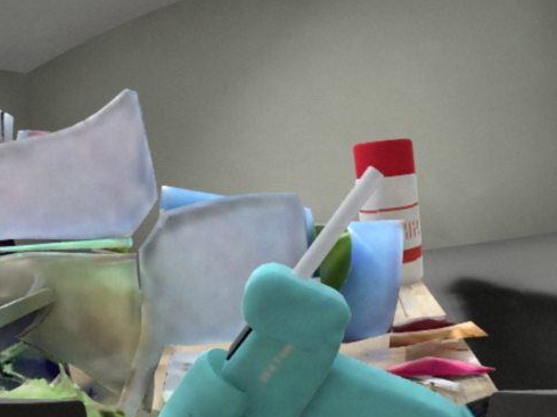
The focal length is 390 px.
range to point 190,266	25.8 centimeters
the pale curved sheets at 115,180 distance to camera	26.4 centimeters
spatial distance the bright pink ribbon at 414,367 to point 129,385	18.9 centimeters
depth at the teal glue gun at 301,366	14.8 centimeters
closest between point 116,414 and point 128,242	point 116,414
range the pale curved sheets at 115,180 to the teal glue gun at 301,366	19.2 centimeters
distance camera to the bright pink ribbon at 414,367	24.2 centimeters
